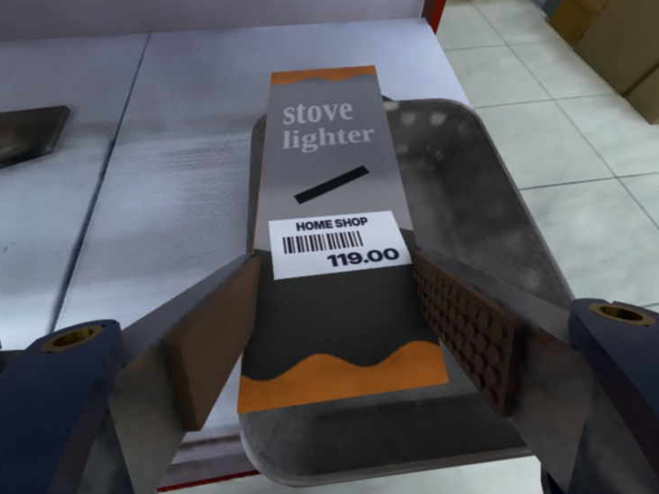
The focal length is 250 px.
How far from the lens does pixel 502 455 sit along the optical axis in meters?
0.14

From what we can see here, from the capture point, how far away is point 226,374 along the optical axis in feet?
0.20

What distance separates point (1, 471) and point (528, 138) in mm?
1667

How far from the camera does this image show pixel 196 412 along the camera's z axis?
0.05 meters

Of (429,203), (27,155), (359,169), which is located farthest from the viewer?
(27,155)

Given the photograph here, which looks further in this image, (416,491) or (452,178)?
(416,491)

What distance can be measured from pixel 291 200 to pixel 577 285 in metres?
1.22

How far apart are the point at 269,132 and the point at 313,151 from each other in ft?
0.09

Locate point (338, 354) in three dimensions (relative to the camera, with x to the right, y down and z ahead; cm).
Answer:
(0.3, 3.3, 7.8)

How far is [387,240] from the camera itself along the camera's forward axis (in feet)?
0.32

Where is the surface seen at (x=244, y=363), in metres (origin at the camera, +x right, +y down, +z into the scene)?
(-0.026, 0.036, 0.077)

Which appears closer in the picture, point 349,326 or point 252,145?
point 349,326

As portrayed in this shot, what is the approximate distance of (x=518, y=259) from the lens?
21.5 centimetres

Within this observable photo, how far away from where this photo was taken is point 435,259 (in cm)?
7.8

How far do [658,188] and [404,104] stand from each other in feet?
5.25

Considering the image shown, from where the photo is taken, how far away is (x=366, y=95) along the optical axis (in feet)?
0.47

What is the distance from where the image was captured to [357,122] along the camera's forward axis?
0.437ft

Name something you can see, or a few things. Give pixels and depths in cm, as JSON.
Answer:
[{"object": "dark flat slab", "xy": [32, 140], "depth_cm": 32.4}, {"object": "stove lighter box", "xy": [350, 278], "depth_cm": 9.0}]
